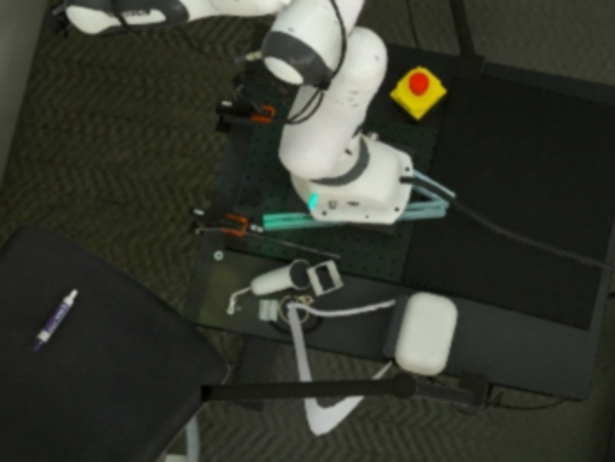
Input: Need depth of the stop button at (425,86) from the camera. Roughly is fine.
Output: 12 feet
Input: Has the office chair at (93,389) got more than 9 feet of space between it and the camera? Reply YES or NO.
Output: YES
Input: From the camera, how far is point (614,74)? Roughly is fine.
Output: 15 feet
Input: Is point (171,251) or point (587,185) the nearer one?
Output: point (587,185)
